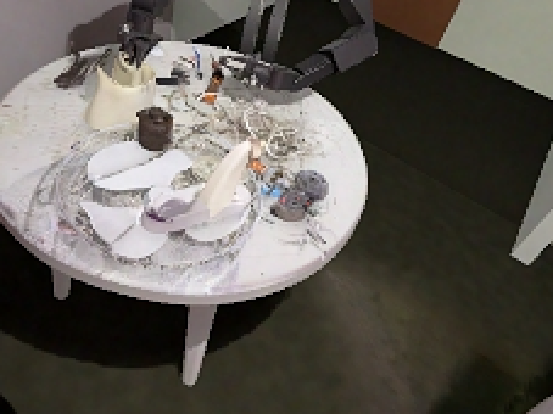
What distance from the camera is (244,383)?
176.6 centimetres

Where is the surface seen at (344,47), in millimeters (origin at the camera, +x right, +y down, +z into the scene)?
(208, -509, 1470)

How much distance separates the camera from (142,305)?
72.90 inches

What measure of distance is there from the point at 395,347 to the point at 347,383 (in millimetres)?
278

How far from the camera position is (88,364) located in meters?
1.662

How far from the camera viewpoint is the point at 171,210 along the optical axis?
1.047 m

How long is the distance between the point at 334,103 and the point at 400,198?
2.772 ft

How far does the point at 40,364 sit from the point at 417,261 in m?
1.650

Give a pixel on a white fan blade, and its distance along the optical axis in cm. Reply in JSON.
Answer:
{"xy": [166, 164], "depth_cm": 123.6}

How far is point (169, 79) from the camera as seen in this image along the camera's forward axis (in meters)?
1.533

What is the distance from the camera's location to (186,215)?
1.047 metres

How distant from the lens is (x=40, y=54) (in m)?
2.243

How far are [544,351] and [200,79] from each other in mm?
1804

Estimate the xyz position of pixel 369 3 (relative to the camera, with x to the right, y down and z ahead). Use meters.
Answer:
(0.291, -0.660, 1.490)

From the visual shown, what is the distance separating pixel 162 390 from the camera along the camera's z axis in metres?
1.673
